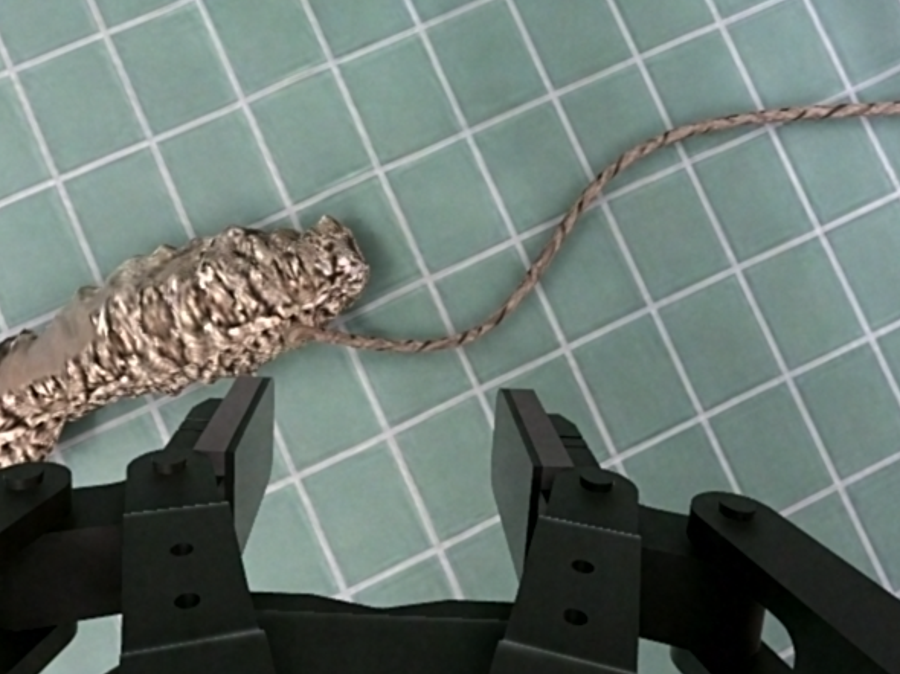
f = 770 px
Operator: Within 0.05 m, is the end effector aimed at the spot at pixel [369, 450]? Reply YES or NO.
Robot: NO
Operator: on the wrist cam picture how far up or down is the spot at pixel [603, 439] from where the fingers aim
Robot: down: 0.065 m
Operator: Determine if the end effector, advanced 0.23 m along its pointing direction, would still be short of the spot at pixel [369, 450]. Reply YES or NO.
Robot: NO
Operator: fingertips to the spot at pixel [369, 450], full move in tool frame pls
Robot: left: 0.007 m, down: 0.066 m and forward: 0.131 m
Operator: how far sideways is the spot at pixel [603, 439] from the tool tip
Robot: right: 0.084 m
